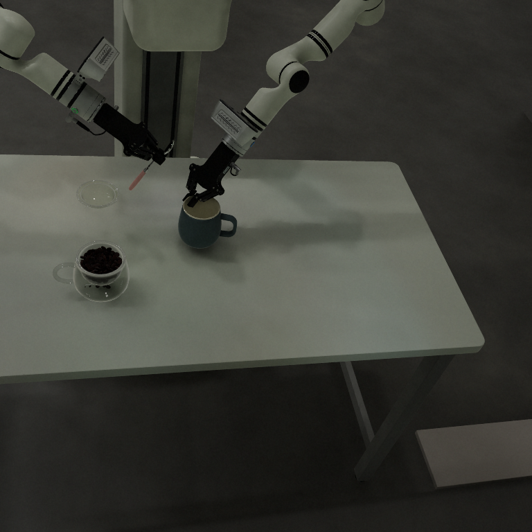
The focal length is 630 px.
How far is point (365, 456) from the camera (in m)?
1.771
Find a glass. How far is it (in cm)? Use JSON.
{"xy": [89, 284], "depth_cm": 116.4}
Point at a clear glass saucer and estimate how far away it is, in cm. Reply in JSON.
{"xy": [101, 190], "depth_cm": 141.4}
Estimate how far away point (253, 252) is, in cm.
137.0
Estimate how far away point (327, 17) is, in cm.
120.9
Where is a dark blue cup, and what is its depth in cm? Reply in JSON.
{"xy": [208, 226], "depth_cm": 128.1}
